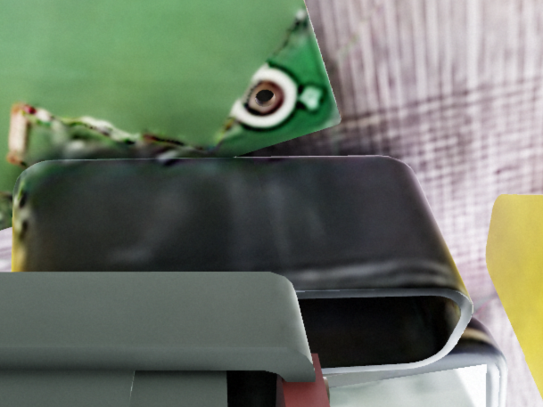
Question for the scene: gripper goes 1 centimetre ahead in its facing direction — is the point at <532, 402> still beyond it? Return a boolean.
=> True
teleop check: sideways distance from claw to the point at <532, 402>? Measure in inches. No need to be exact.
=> Around 3 inches to the right.
